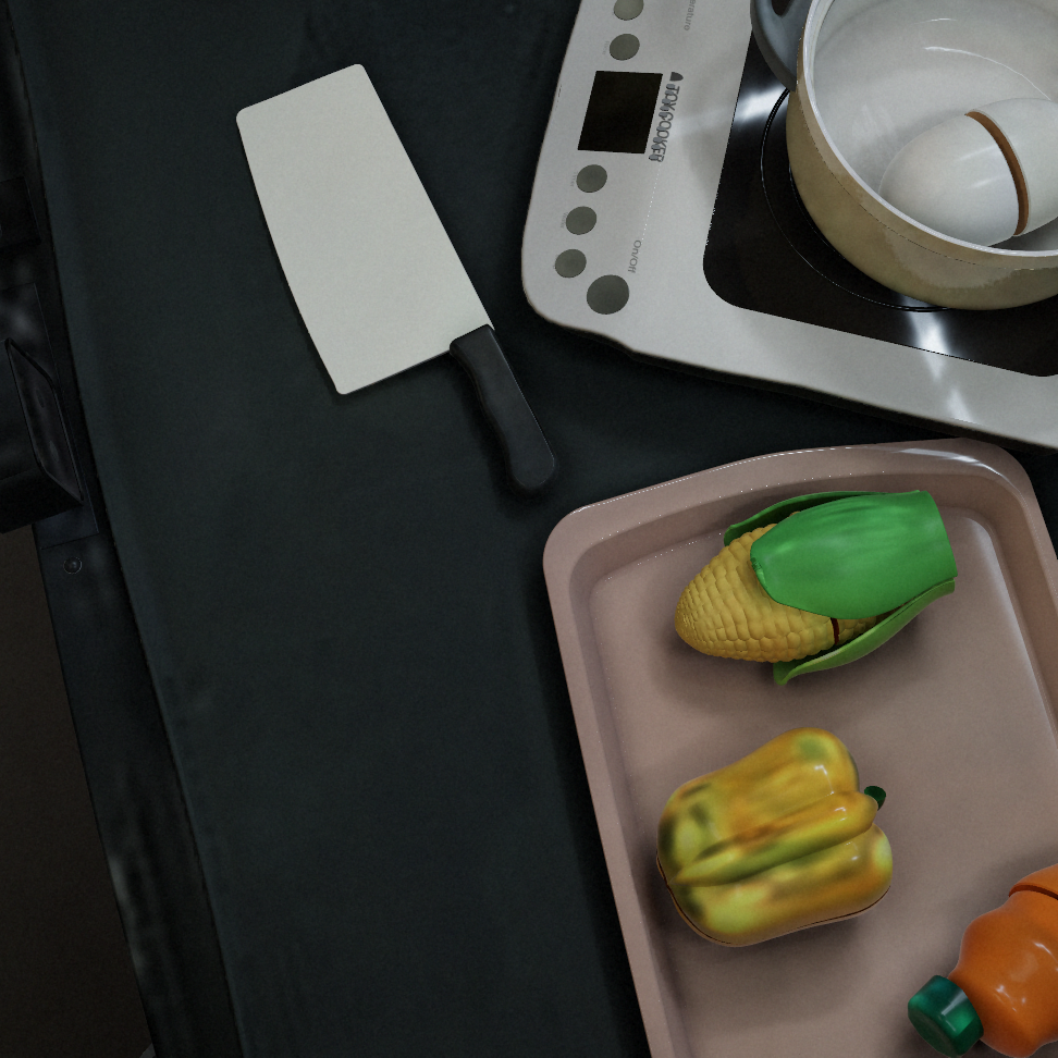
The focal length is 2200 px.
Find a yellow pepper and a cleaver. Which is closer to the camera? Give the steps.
Yellow pepper: at (798, 864), depth ≈ 58.0 cm
Cleaver: at (384, 283), depth ≈ 68.4 cm
Comparison: 58.0 < 68.4
Answer: yellow pepper
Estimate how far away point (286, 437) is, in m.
0.671
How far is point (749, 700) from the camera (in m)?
0.640
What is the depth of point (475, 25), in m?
0.724
